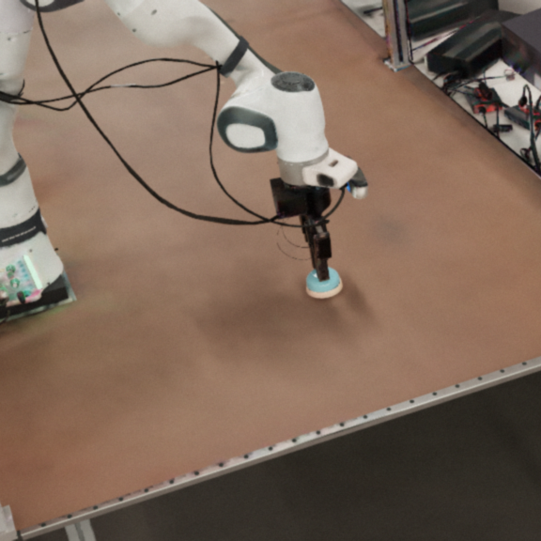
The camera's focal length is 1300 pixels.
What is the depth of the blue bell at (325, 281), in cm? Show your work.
True size ≈ 6.2 cm
Edges: (306, 286), (340, 279)
Apparent size = √((340 - 306)² + (286 - 279)²) = 35 px
Depth = focal length × true size / apparent size = 1300 × 6.2 / 35 = 230.3 cm
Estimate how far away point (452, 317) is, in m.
2.215
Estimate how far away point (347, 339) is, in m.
2.202
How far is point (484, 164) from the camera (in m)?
2.645
